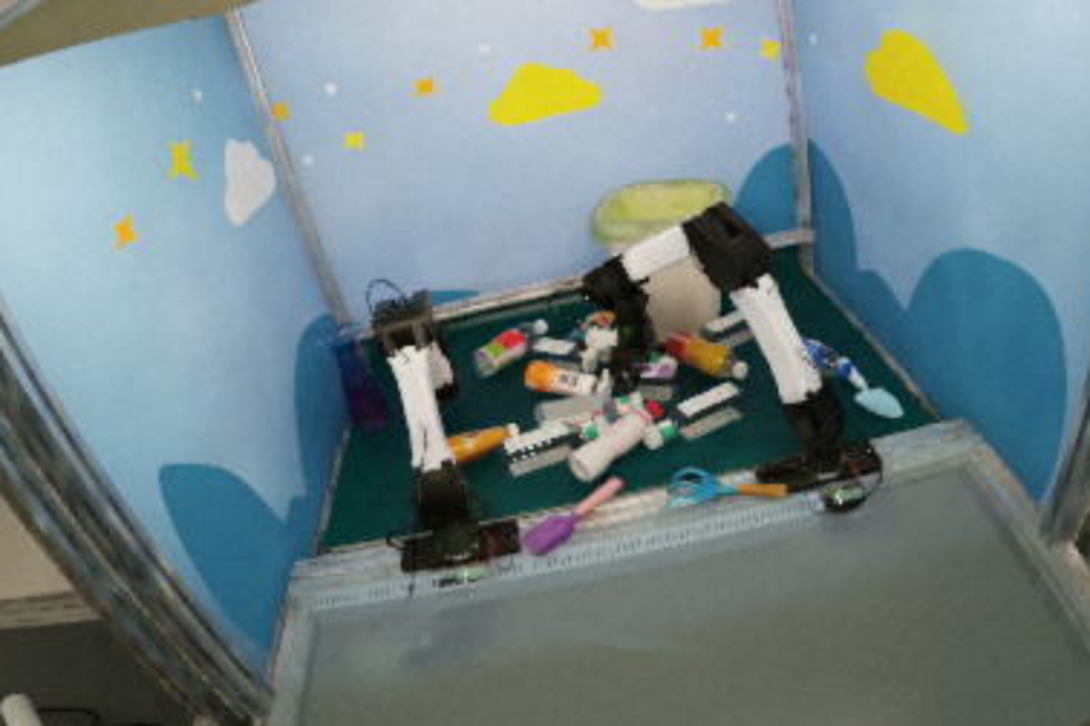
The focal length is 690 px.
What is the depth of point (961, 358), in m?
1.056
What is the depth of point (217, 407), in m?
1.045
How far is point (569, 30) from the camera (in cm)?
135.7
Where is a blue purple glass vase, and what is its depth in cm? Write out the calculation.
Pixel: (364, 410)
Endpoints: (334, 325), (380, 426)
Span in the image = sqrt((380 - 334)^2 + (426 - 325)^2) = 111 px
Physical span: about 23.4 cm
Distance = focal length * physical span / span in the image = 690 * 23.4 / 111 = 145.5 cm
